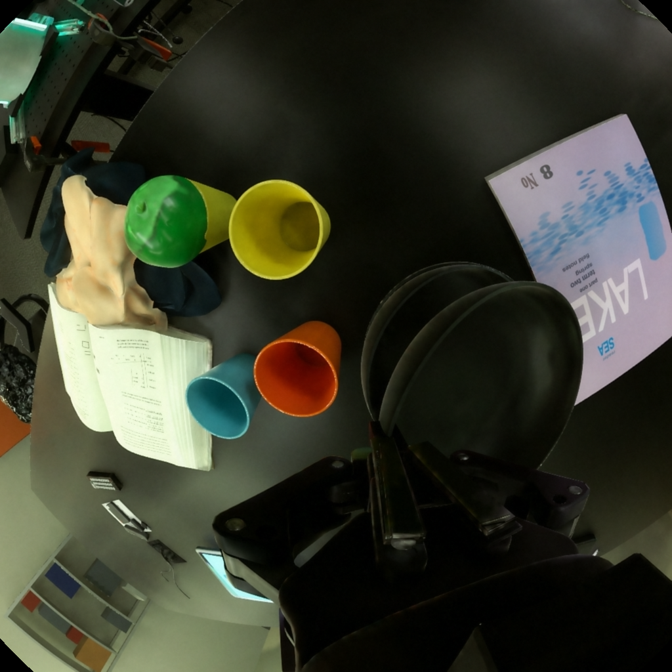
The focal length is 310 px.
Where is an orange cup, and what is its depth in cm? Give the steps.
Location: (280, 372)
Opposite edges: (293, 415), (300, 325)
Size in pixels = √((300 − 293)² + (415 − 325)²) = 90 px
Physical size ≈ 8.6 cm
Distance = focal length × physical size ÷ size in pixels = 310 × 8.6 ÷ 90 = 29.6 cm
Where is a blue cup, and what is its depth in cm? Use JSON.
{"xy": [231, 392], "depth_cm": 37.0}
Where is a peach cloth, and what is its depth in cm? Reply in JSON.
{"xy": [88, 291], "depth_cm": 29.0}
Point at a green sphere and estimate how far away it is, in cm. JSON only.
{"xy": [169, 228], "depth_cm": 20.0}
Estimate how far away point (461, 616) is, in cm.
2.6
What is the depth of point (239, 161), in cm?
28.5
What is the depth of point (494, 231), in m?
0.27
